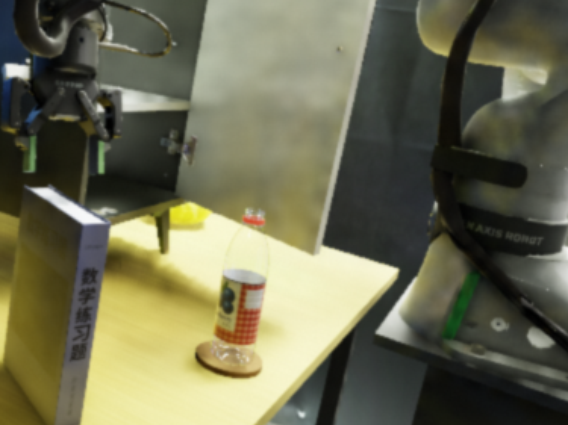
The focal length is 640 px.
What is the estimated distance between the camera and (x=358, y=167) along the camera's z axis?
2165 mm

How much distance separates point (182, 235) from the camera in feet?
5.020

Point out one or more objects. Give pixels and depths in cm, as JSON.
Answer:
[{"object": "clear bottle", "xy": [249, 279], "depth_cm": 90.5}, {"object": "book", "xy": [46, 348], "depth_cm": 70.4}]

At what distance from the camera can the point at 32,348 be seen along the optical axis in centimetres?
73.2

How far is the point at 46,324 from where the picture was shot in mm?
703

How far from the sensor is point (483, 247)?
68.4 centimetres

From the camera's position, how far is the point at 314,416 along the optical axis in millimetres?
2223

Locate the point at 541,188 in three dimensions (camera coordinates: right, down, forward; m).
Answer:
(0.227, -0.025, 0.669)

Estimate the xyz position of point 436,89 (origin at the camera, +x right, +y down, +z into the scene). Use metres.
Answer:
(0.428, -0.373, 2.061)

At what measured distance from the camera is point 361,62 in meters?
1.046

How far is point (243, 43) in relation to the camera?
1.181 metres
